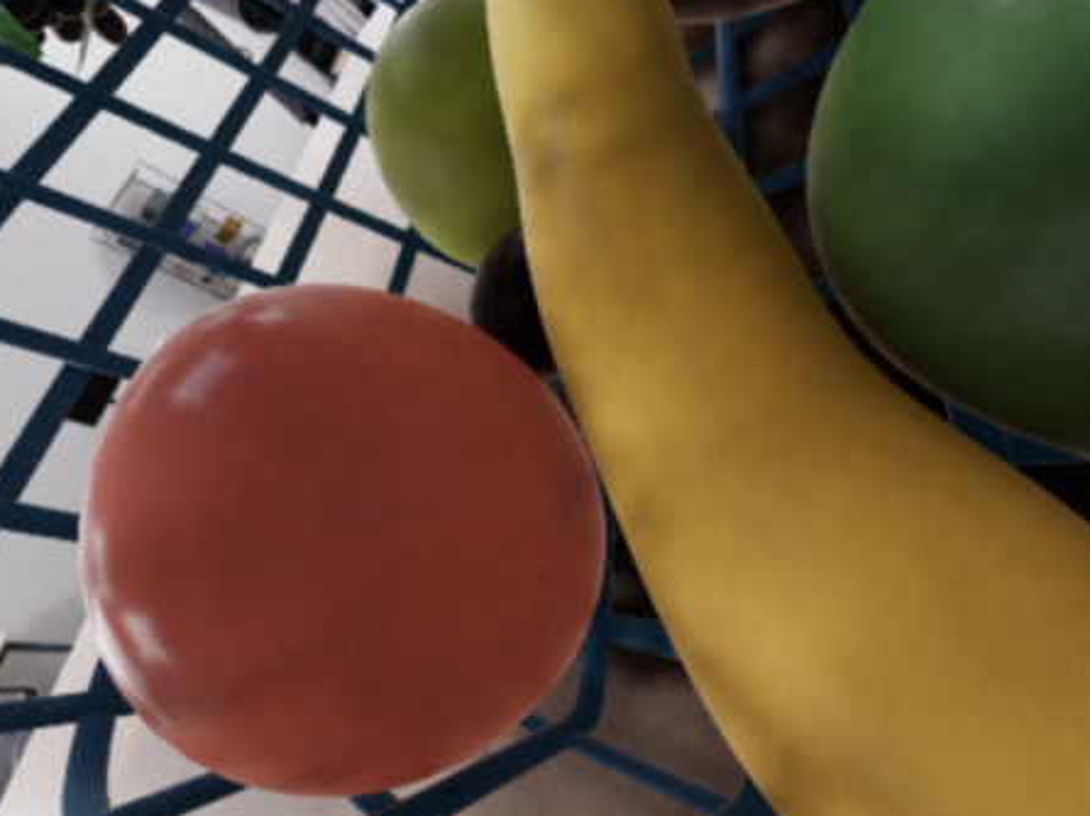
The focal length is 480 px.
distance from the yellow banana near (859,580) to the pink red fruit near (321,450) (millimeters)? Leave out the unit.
52
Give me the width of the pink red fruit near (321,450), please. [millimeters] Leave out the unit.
70
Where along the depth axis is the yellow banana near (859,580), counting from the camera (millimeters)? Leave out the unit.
36
